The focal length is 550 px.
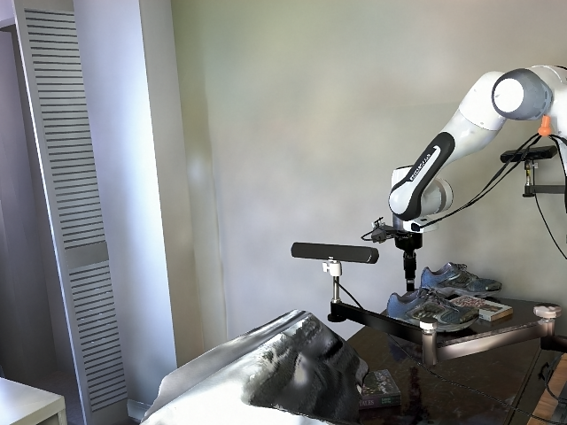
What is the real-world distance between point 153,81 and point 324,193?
90.3 cm

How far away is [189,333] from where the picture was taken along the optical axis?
2.625 meters

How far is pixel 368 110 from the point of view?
80.59 inches

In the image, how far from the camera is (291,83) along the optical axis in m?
2.204

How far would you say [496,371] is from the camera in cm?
133.0

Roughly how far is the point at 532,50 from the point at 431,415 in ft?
3.881

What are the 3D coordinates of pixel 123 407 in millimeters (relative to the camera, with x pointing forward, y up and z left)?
(2780, -986, 807)

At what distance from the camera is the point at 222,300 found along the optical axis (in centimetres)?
259.8

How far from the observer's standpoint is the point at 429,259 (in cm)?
201.4

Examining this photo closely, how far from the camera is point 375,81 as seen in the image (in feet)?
6.605

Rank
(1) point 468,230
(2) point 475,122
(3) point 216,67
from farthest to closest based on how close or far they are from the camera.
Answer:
(3) point 216,67 > (1) point 468,230 > (2) point 475,122

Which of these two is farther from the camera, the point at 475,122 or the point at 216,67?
the point at 216,67

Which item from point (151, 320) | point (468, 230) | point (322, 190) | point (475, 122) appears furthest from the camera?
point (151, 320)

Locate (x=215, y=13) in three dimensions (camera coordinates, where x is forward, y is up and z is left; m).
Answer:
(2.349, 0.848, 0.289)

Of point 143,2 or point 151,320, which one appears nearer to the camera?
point 143,2

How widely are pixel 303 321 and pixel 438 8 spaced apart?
4.475ft

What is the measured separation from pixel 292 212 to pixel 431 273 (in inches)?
26.47

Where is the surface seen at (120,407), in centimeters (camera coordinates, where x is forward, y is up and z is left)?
(277.1, -98.3, 81.8)

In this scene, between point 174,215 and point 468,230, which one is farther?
point 174,215

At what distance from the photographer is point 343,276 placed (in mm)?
2222

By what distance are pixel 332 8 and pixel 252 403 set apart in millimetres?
1683

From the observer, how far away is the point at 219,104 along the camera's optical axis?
95.19 inches

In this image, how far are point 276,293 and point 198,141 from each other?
77.6 centimetres
